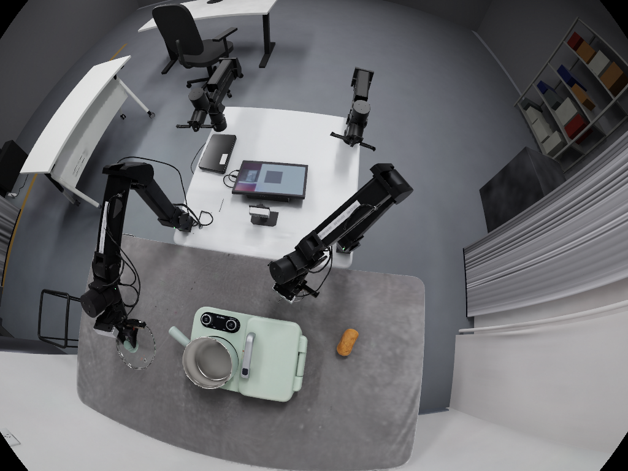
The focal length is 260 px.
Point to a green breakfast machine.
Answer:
(276, 352)

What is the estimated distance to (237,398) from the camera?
27.94 inches

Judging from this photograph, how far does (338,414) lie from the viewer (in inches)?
28.11

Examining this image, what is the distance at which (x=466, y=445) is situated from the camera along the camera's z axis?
0.729 meters

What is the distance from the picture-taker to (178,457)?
0.551m

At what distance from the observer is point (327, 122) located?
1101mm

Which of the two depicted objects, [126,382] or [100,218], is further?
[126,382]

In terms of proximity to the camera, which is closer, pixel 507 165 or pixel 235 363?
pixel 235 363

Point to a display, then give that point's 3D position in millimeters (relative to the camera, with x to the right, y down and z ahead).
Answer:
(294, 181), at (-73, -205, 946)

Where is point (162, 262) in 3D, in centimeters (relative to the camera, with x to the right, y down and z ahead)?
(-58.0, 10.4, 85.3)

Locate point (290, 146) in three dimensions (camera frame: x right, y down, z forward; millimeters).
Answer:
(-101, -379, 1045)

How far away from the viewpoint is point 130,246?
861 millimetres

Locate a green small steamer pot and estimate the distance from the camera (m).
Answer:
[206, 356], 0.702 m

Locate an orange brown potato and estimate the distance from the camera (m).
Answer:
[348, 344], 0.758 m

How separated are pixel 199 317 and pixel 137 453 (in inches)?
22.33

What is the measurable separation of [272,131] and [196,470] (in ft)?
4.449

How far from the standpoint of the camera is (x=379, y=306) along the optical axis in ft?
2.821

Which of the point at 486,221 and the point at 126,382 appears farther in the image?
the point at 486,221

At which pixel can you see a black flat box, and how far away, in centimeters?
(214,154), 99.0 centimeters

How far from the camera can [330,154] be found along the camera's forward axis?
104.4 centimetres

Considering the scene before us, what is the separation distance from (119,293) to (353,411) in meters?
0.807

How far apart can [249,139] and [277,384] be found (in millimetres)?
962
